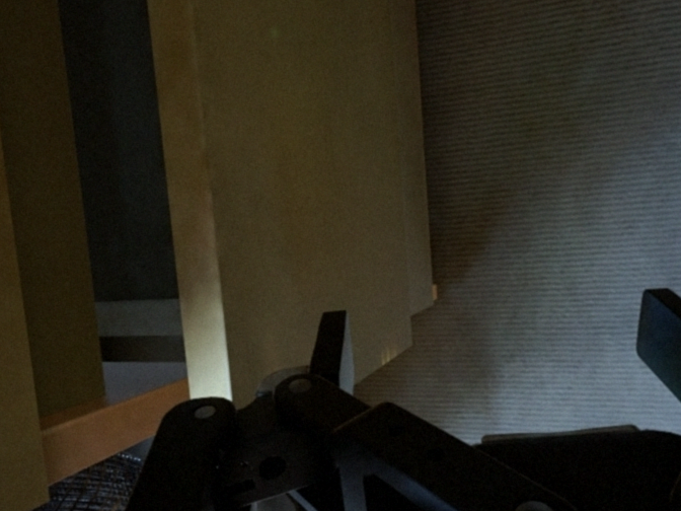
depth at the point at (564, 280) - 58.2cm
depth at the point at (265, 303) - 20.3cm
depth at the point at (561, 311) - 58.5cm
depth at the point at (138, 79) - 42.8cm
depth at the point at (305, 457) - 11.2cm
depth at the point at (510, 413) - 61.2cm
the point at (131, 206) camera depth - 43.7cm
